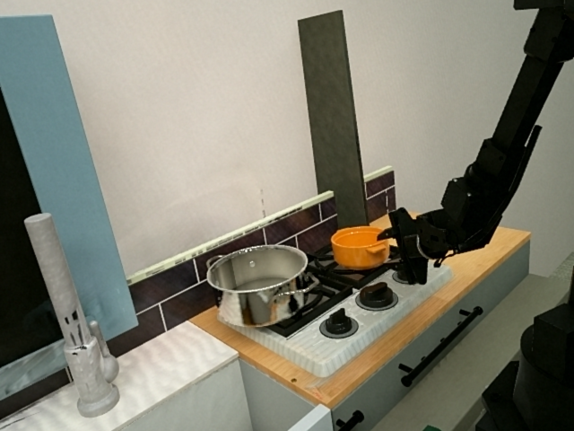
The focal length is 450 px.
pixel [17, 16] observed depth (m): 0.47
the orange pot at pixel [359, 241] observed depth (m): 0.77
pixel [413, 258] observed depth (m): 0.58
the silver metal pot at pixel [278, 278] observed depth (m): 0.70
